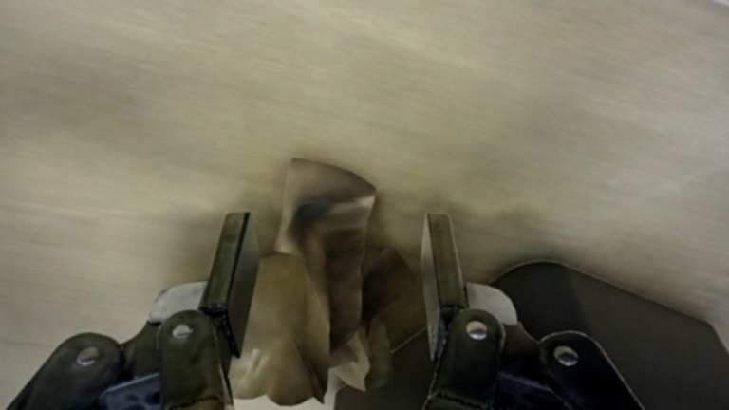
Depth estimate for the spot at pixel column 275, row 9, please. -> 0.113 m
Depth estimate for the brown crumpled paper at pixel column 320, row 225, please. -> 0.146 m
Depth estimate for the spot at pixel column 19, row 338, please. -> 0.230 m
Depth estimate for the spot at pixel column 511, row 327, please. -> 0.119 m
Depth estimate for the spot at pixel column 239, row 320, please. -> 0.133 m
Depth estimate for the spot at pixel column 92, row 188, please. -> 0.156 m
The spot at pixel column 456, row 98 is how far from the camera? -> 0.131 m
